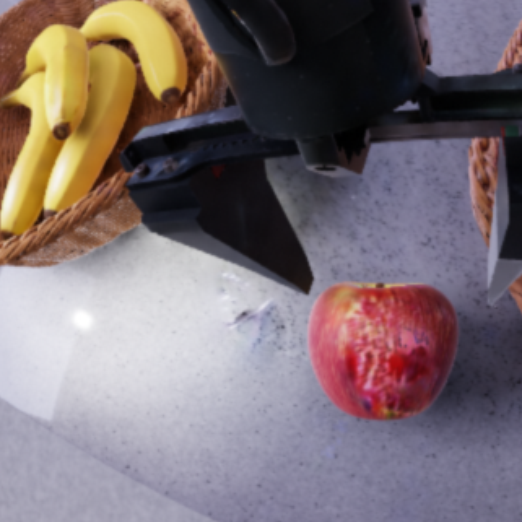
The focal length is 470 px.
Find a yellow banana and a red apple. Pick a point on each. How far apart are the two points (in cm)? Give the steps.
Yellow banana: pixel (147, 33), depth ≈ 34.9 cm
Red apple: pixel (397, 335), depth ≈ 19.5 cm
Offset in the image plane ≈ 30.3 cm
Depth offset = 34.9 − 19.5 = 15.4 cm
Total distance = √(offset in the image plane² + depth offset²) = √(30.3² + 15.4²) = 34.0 cm
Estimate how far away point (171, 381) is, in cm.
28.4
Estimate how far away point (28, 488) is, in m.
1.094
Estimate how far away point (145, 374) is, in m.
0.289
